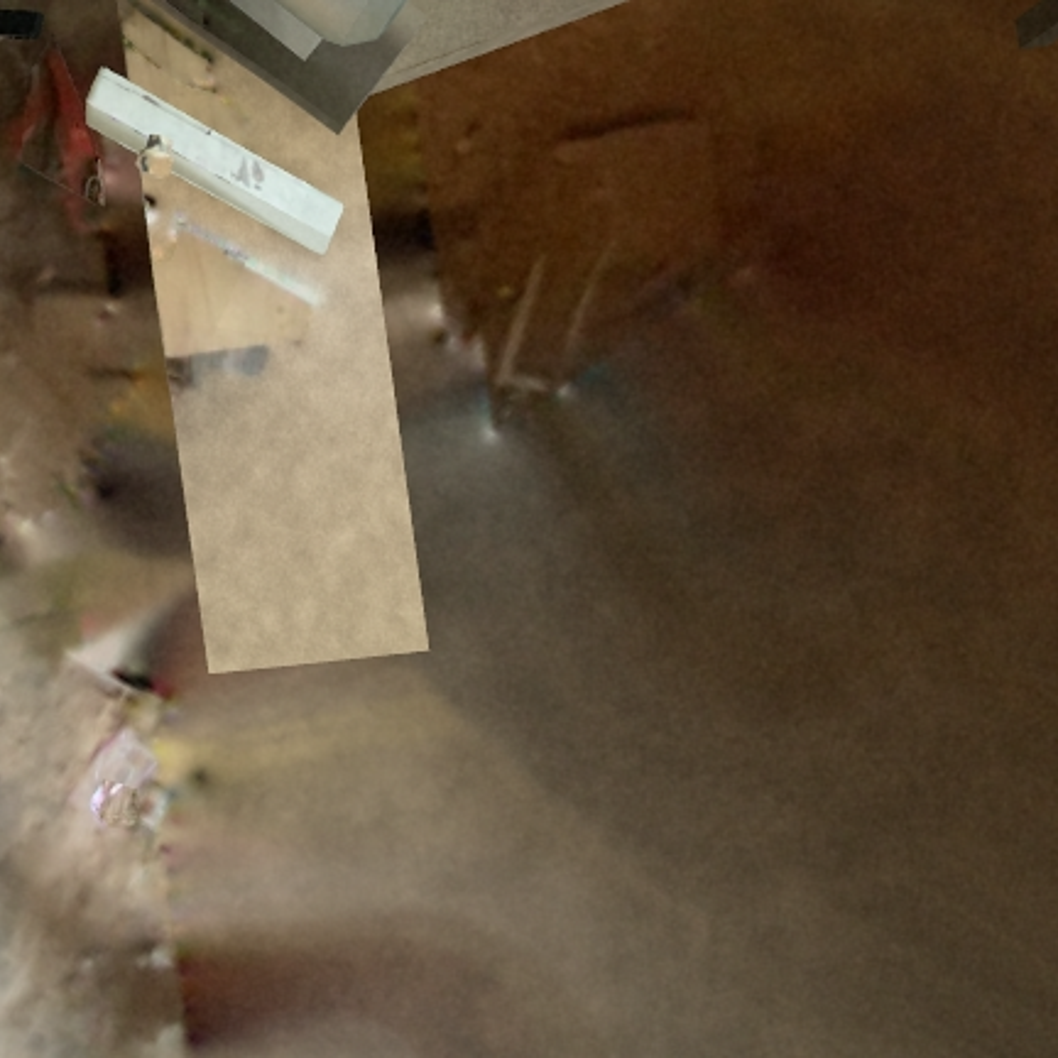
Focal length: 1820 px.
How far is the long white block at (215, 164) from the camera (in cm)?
177.5
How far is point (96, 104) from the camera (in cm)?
177.5
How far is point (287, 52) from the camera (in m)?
1.829
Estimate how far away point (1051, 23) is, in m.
2.476
